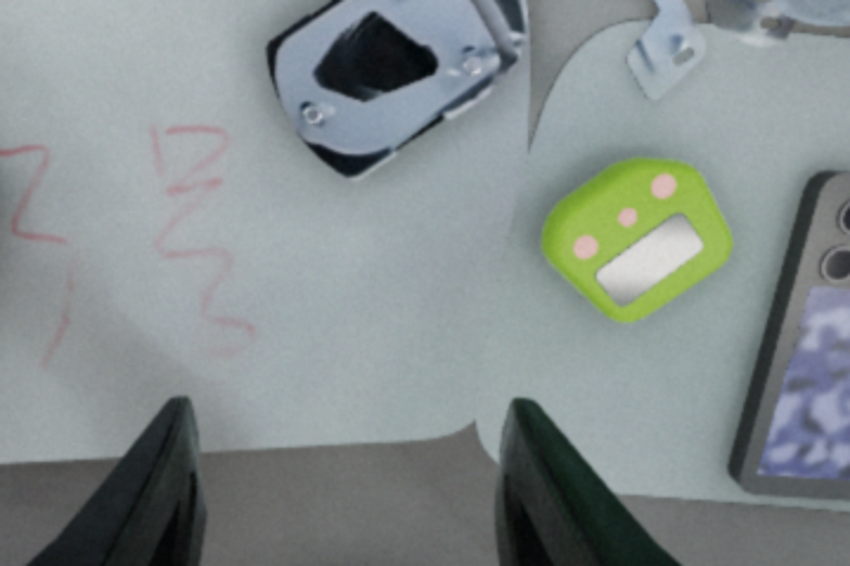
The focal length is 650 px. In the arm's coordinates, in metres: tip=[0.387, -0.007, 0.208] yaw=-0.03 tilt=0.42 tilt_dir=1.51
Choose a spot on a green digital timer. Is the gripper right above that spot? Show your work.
Green digital timer: pixel (633, 226)
Going straight down, the gripper lands at: (335, 215)
Error right in the image ≈ 0.127 m
Error up in the image ≈ 0.000 m
Image right, in the arm's axes = (cos(yaw), sin(yaw)) = (cos(-0.03), sin(-0.03)) = (1.000, -0.030)
Image up, in the arm's axes = (-sin(yaw), cos(yaw)) = (0.030, 1.000)
Move = error right × image right + error up × image up = 0.127 × (1.000, -0.030) + 0.000 × (0.030, 1.000) = (0.127, -0.004) m
Target = tip + move = (0.387, -0.007) + (0.127, -0.004) = (0.514, -0.011) m
Distance to move = √(0.127² + (-0.004)²) = 0.127 m
Lined up (within 0.02 m)? 0.127 ≥ 0.02, so no
